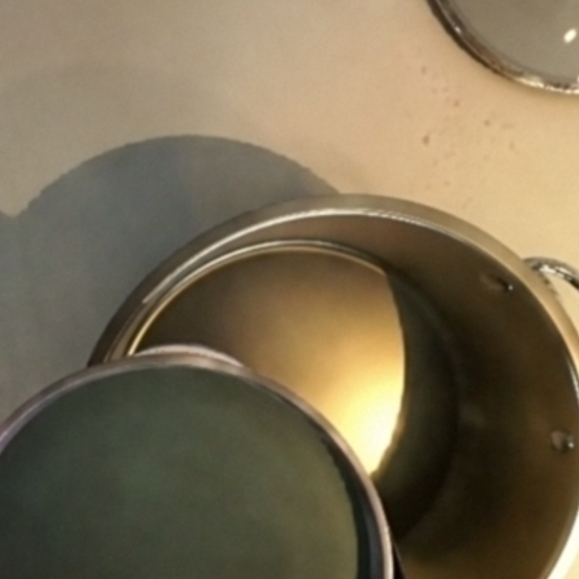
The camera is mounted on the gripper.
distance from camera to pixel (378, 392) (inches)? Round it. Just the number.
12

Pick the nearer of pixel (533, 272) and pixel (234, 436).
pixel (234, 436)

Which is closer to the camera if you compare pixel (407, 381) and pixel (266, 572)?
pixel (266, 572)

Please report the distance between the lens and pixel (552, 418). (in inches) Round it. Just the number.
10

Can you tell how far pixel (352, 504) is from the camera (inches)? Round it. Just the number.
4

